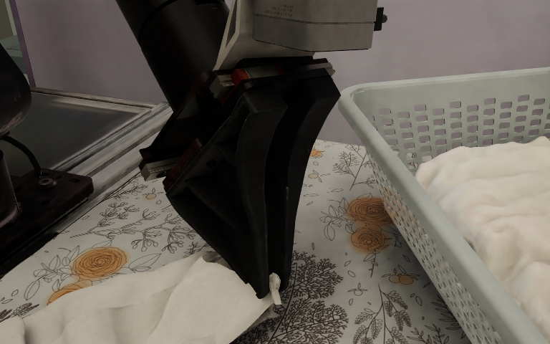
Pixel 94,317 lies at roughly 30 cm from the camera.
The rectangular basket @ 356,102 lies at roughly 43 cm from the camera.
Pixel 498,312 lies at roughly 22 cm from the camera.
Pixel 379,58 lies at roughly 58 cm from the camera.
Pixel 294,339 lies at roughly 34 cm from the camera.
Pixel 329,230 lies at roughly 45 cm from the camera.
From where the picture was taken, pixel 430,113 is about 45 cm away.
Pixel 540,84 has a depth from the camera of 46 cm.
